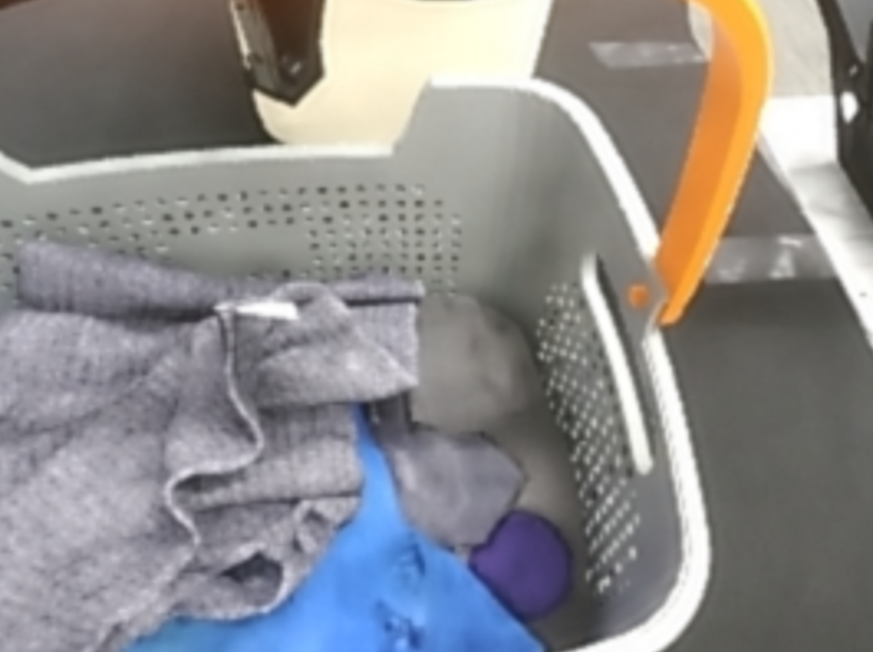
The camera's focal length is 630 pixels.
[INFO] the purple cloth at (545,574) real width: 0.051 m
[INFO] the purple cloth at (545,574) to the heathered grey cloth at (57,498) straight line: 0.221 m
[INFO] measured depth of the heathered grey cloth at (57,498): 0.250 m
